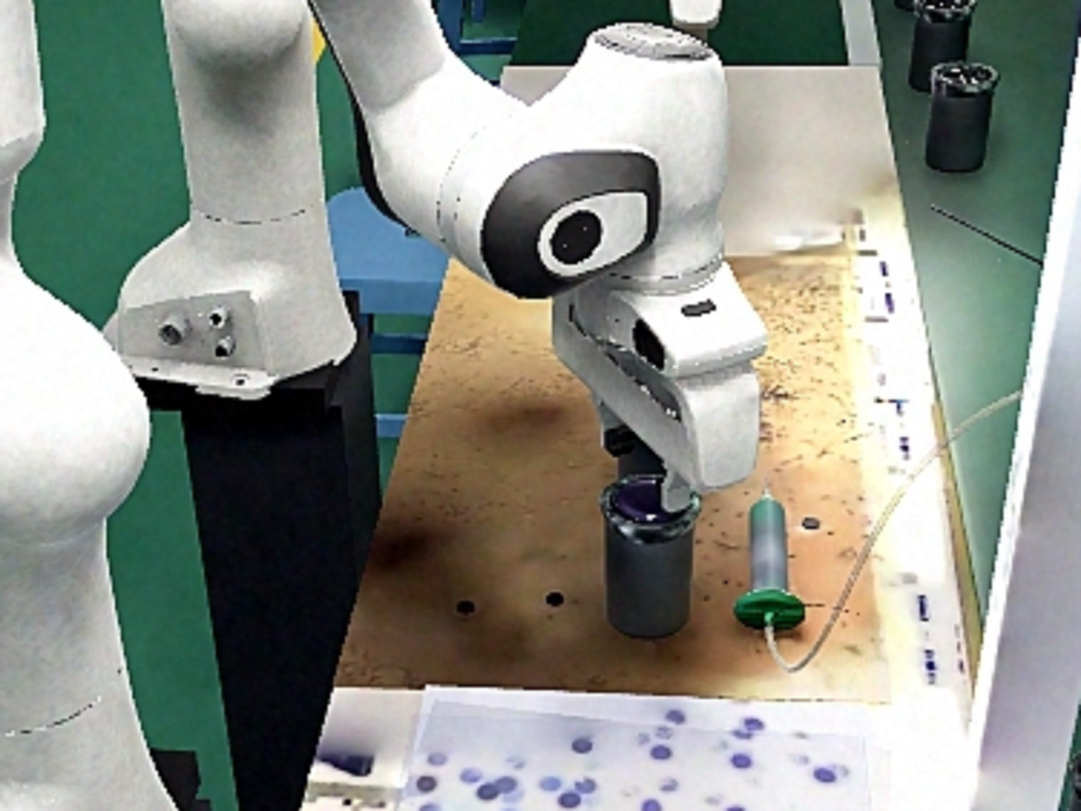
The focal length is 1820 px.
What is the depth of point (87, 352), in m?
0.816
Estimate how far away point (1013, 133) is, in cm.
192.7
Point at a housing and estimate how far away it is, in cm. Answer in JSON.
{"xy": [944, 148], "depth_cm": 184.2}
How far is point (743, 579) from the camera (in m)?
1.287
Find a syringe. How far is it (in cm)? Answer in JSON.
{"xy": [760, 527], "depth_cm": 129.3}
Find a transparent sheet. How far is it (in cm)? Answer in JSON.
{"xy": [826, 717], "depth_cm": 116.0}
